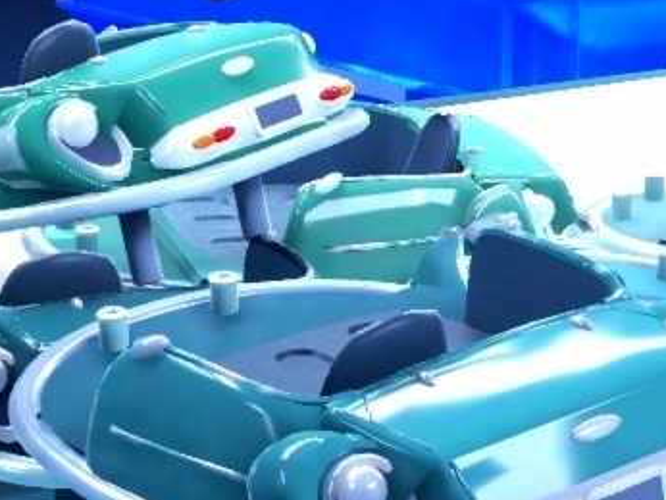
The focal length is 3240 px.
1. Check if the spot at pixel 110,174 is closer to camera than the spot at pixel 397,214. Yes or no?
Yes.
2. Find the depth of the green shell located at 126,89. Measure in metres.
0.915
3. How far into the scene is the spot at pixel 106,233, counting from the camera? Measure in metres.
1.115
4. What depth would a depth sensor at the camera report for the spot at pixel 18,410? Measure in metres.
0.814
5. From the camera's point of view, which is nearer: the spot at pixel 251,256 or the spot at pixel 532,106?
spot at pixel 251,256
